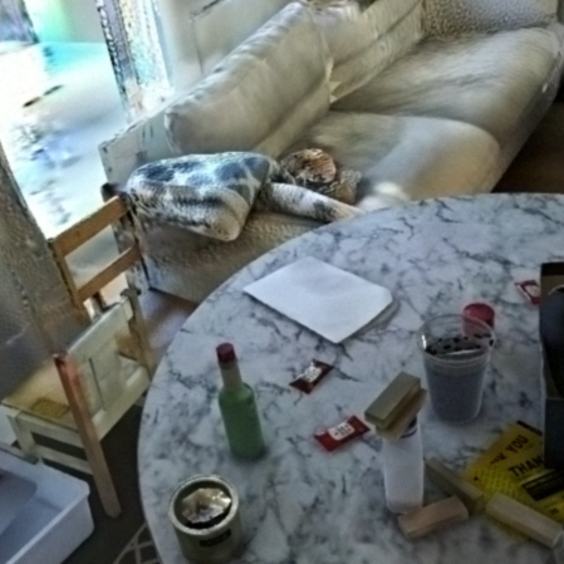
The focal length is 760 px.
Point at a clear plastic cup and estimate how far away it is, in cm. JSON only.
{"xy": [455, 403], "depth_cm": 97.0}
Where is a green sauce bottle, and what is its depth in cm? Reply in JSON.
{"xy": [233, 412], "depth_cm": 96.4}
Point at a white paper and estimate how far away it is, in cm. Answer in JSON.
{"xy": [293, 288], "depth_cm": 129.5}
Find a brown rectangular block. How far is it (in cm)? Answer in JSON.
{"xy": [402, 382], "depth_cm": 84.8}
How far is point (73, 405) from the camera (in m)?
1.714
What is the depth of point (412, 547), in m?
0.858
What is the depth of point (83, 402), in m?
1.716
